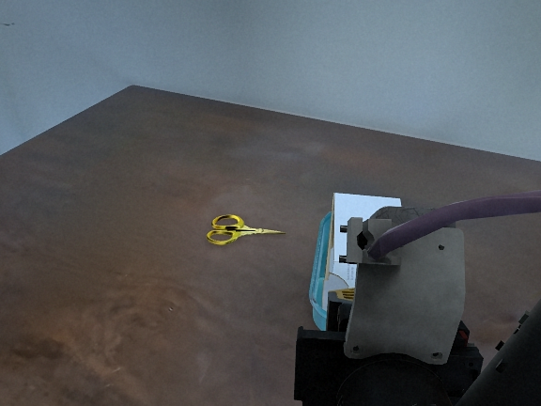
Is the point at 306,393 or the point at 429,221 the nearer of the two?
the point at 429,221

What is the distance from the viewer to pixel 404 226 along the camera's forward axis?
0.386 feet

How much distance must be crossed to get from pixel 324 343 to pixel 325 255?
230mm

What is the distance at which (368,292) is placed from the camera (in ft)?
0.510

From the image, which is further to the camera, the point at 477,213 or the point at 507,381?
the point at 477,213

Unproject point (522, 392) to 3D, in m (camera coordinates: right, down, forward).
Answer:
(0.060, 0.045, 0.073)

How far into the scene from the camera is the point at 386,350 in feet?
0.524

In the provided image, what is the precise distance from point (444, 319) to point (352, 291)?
0.315ft

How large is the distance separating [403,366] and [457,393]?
0.155 feet

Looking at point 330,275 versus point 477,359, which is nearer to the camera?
point 477,359

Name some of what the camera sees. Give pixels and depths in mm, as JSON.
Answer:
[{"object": "yellow handled scissors", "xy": [239, 229], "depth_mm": 440}]

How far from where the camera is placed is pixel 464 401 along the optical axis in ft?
0.298

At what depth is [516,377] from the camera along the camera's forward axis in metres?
0.076

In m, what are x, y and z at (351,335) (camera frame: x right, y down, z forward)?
(0.042, 0.067, 0.160)

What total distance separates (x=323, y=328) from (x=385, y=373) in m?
0.173

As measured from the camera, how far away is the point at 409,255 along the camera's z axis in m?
0.156

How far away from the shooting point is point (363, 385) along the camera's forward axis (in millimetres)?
150

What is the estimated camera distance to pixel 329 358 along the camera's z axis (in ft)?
0.573
